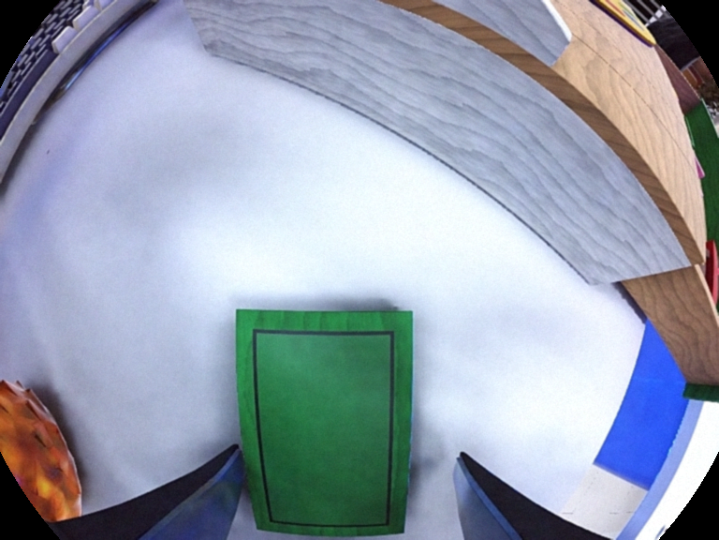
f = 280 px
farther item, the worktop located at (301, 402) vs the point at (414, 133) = The point at (414, 133).
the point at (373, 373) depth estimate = 6.6cm.
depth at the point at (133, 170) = 8.5cm.
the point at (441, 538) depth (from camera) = 6.7cm.
